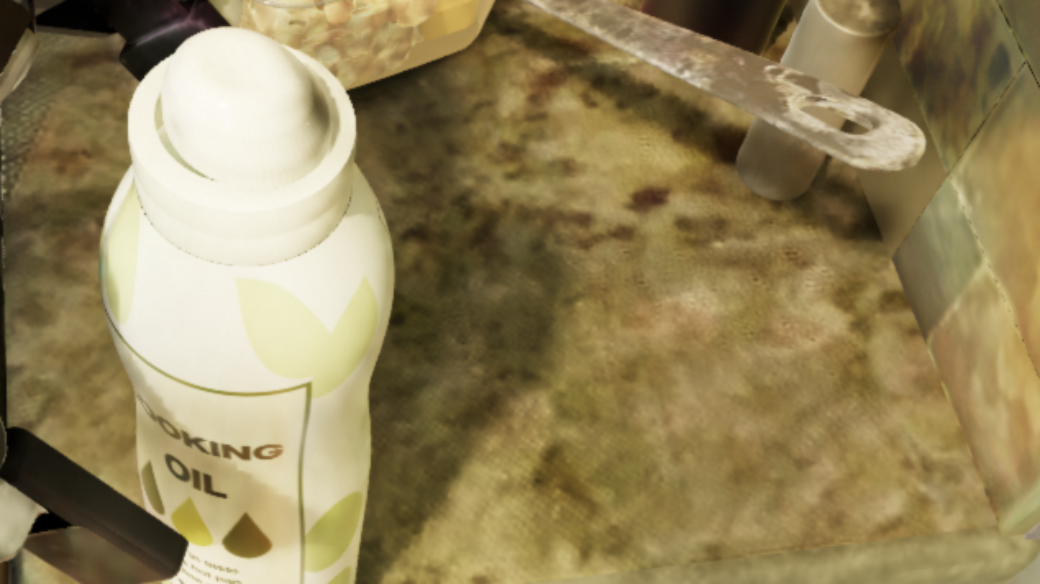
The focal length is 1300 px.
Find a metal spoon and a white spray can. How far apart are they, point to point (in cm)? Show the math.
Metal spoon: pixel (757, 82), depth ≈ 31.6 cm
White spray can: pixel (217, 315), depth ≈ 21.1 cm
Gap across the image ≈ 13.1 cm
Depth gap = 31.6 - 21.1 = 10.5 cm
Straight-line distance = √(gap across the image² + depth gap²) = √(13.1² + 10.5²) = 16.8 cm
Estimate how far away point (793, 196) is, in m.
0.453
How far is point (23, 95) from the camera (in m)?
0.441
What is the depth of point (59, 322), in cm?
40.2
